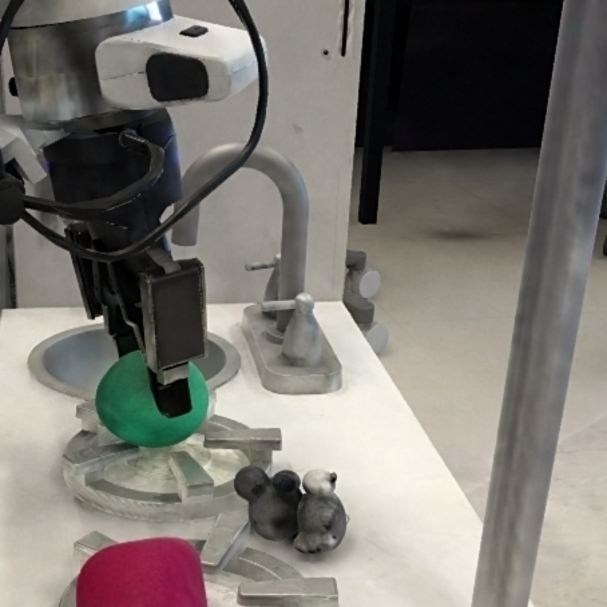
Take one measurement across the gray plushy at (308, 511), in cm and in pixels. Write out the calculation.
Actual size ≈ 5.4 cm
Edge pixels: (248, 508), (346, 513)
Apparent size = sqrt((346 - 248)^2 + (513 - 508)^2) = 98 px
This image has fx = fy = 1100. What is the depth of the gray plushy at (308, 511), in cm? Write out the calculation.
Distance = focal length * actual size / apparent size = 1100 * 5.4 / 98 = 60.6 cm
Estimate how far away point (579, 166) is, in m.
0.410
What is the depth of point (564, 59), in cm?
40.0
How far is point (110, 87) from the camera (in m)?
0.545
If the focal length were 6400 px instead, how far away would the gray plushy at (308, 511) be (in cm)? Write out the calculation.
Distance = focal length * actual size / apparent size = 6400 * 5.4 / 98 = 352.7 cm
